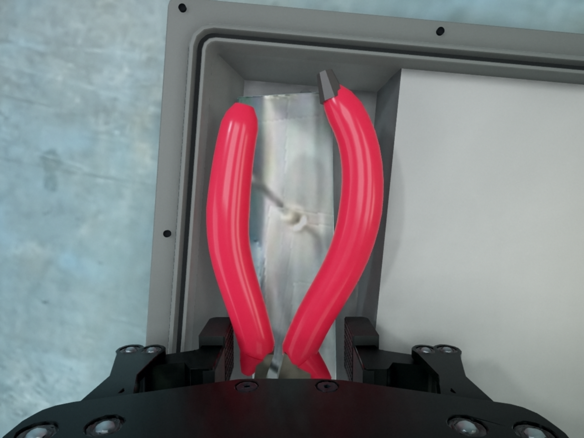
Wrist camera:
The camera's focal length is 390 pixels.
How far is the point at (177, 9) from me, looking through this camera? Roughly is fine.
12 cm

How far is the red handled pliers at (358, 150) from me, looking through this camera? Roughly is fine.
12 cm

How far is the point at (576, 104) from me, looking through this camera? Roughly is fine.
13 cm

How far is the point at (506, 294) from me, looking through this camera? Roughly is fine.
13 cm

